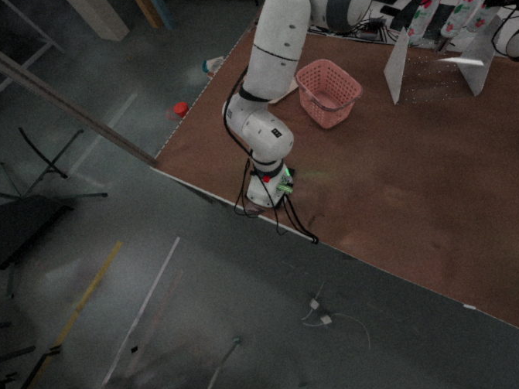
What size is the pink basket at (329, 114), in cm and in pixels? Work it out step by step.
Physical span ≈ 31.4 cm
Edges: (302, 67), (348, 113)
Span in the image = sqrt((348 - 302)^2 + (113 - 67)^2) = 65 px
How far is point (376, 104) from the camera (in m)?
0.95
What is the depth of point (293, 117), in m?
1.00
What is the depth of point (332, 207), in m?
0.80
